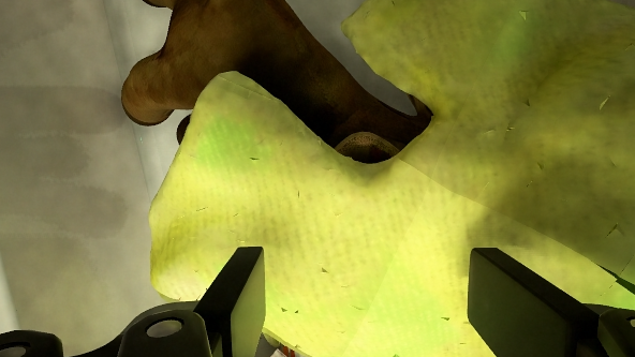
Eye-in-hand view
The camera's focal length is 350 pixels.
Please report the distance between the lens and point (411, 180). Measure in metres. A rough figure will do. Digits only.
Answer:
0.10
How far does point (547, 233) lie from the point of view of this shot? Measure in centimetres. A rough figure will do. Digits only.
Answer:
9
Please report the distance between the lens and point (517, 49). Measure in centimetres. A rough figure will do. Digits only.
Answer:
10
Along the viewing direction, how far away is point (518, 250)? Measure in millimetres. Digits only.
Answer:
98
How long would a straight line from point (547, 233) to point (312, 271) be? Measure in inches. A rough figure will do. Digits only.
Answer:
3
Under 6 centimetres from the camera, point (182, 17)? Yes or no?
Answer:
No.
